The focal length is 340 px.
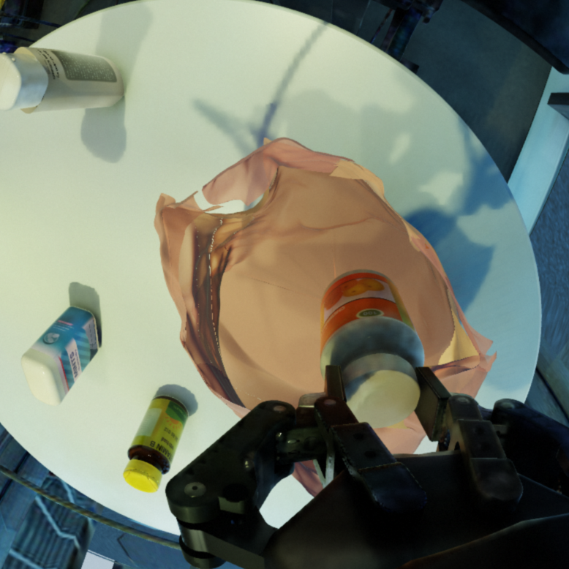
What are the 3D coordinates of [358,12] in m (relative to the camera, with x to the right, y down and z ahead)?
(0.156, -0.640, 0.614)

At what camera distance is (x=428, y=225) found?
0.252 metres

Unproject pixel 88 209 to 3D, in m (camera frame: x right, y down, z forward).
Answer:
(-0.178, -0.070, 0.272)

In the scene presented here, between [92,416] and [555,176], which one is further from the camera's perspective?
[555,176]

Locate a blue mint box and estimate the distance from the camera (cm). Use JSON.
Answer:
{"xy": [61, 366], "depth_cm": 26.4}

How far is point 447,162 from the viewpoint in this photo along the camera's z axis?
22.7 cm

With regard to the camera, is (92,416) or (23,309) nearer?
(23,309)

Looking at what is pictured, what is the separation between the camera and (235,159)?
24.5 centimetres

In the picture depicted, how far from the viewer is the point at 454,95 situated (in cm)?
104.0

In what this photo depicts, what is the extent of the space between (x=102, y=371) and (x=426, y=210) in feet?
1.263

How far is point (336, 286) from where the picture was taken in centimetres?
21.3

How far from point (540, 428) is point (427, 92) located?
22.4 cm

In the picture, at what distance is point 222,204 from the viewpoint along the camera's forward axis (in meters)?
0.262

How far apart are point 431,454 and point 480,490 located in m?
0.028

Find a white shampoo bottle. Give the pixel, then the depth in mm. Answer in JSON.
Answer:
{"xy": [100, 79], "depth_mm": 189}

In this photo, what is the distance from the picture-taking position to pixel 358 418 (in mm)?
154

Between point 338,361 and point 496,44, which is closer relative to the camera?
point 338,361

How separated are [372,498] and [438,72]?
137.3 centimetres

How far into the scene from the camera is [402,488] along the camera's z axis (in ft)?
0.203
